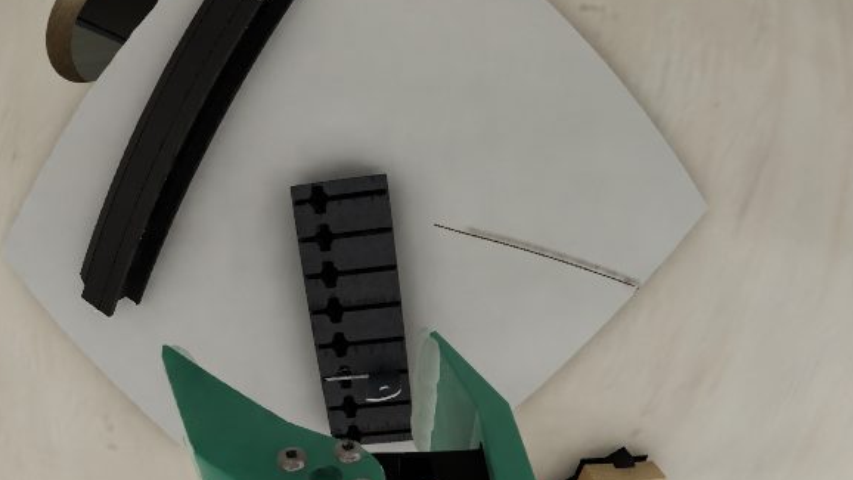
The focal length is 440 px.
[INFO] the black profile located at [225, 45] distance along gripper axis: 0.05 meters
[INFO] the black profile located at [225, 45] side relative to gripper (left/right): Left
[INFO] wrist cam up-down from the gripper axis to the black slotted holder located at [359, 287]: Up by 0.01 meters
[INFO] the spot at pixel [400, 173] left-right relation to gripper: Right
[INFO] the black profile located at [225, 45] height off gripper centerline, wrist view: Up by 0.11 meters
